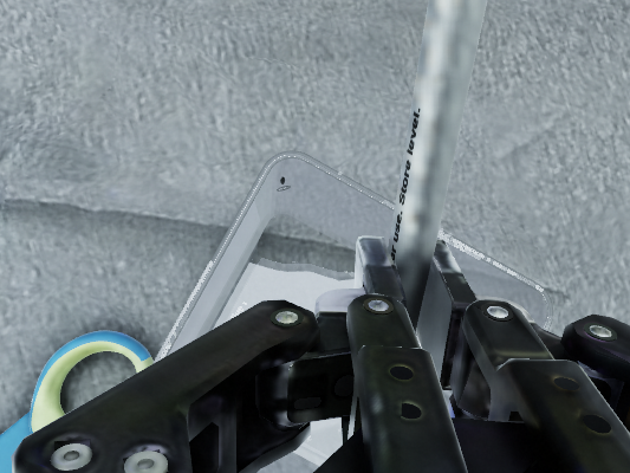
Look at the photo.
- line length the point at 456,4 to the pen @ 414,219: 48mm
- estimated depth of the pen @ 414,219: 148mm
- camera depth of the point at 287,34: 271mm
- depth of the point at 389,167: 274mm
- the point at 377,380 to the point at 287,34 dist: 207mm
